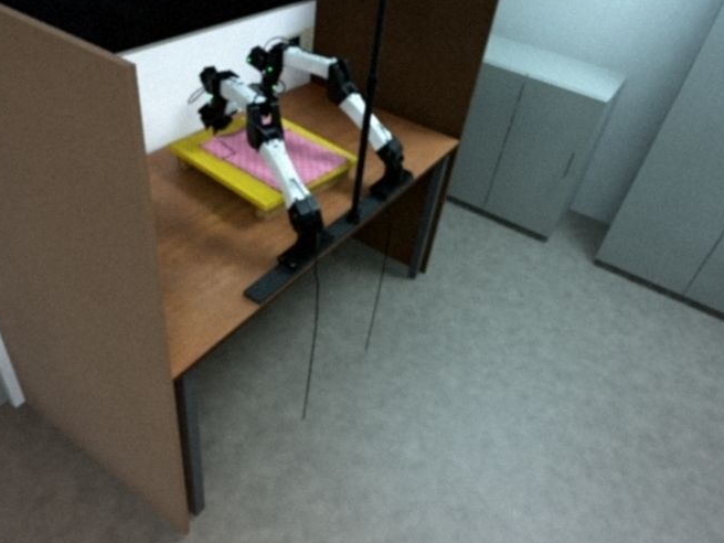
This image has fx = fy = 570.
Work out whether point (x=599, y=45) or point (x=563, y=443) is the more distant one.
point (x=599, y=45)

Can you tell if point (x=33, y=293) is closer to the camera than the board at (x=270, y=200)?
yes

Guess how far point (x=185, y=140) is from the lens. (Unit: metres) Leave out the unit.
1.95

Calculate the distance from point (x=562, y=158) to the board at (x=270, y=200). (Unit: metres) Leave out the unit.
1.78

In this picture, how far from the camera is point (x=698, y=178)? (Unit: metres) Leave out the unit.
2.63

